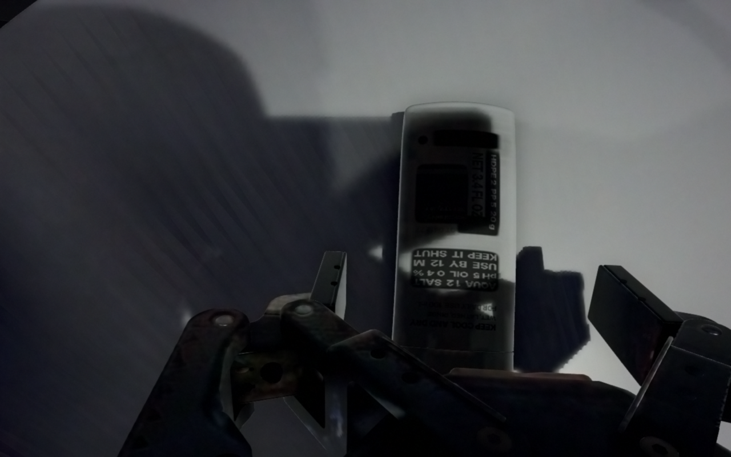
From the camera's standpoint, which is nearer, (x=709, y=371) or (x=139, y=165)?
(x=709, y=371)

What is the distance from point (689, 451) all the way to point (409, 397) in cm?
4.3

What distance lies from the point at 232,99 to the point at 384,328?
4.97 inches

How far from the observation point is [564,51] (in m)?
0.214

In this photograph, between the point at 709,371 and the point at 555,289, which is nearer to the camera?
the point at 709,371

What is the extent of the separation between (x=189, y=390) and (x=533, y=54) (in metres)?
0.203

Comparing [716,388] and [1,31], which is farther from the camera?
[1,31]

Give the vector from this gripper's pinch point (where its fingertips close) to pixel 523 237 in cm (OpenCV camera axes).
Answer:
(3.3, -1.1, 3.0)

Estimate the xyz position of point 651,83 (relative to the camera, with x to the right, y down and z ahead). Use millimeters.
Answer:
(130, -66, 211)

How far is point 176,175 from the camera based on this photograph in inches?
8.31

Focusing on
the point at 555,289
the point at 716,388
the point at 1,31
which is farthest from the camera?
the point at 1,31

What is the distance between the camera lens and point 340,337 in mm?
104

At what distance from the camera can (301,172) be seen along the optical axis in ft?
0.688

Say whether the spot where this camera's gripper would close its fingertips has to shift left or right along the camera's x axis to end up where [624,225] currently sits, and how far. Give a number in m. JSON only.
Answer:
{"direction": "right", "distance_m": 0.077}

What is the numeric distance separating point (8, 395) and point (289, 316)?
16.8 centimetres

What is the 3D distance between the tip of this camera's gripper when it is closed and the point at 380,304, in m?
0.044

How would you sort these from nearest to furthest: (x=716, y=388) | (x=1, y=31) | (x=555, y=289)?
(x=716, y=388)
(x=555, y=289)
(x=1, y=31)

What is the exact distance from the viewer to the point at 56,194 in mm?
212

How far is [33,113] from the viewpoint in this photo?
218mm

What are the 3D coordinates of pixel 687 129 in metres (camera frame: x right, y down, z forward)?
(0.144, -0.044, 0.207)

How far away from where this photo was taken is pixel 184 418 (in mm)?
80

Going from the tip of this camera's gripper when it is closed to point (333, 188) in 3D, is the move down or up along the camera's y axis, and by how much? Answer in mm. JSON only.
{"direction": "up", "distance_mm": 33}

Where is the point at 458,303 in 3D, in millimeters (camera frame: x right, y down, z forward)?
(34, 27, 168)

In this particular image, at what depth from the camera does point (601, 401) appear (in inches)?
3.56

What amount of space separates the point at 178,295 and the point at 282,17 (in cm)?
13.8

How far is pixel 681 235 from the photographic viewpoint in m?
0.200

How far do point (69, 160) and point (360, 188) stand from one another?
0.443 ft
